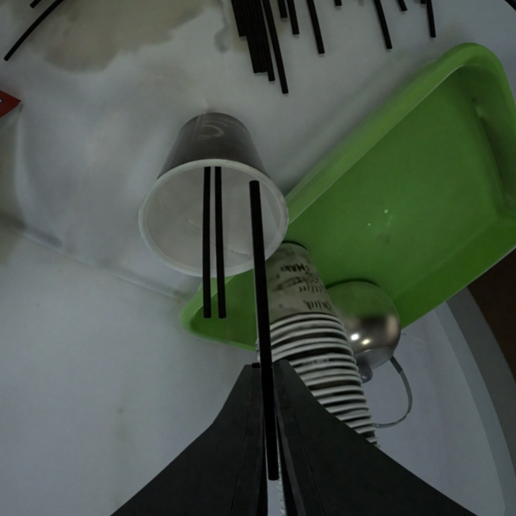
Do we move right or left to line up with the green plastic tray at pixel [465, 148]? -> Right
For the green plastic tray, give the up-or-down offset from the gripper's boresight in the wrist image. -> Up by 3.4 in
What's the along-axis gap between the gripper tips and the green plastic tray? -> 5.9 in
